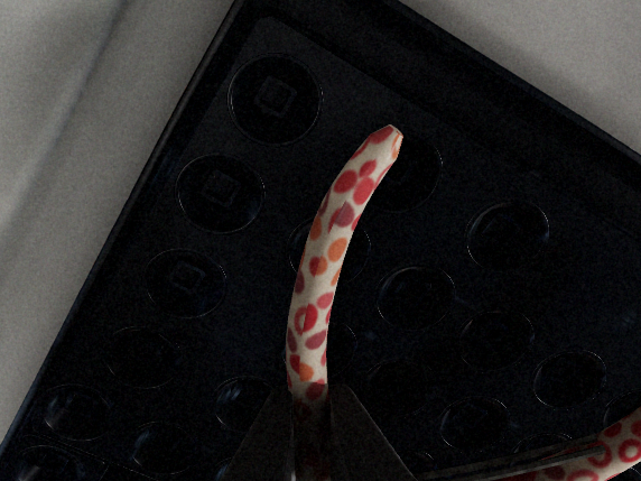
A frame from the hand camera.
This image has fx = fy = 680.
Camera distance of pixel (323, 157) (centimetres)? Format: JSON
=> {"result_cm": 11.4}
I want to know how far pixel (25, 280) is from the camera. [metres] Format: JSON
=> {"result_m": 0.135}
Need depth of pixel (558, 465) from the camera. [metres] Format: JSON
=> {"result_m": 0.121}
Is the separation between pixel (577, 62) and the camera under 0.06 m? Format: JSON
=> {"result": false}
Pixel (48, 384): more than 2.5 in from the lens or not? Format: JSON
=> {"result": true}
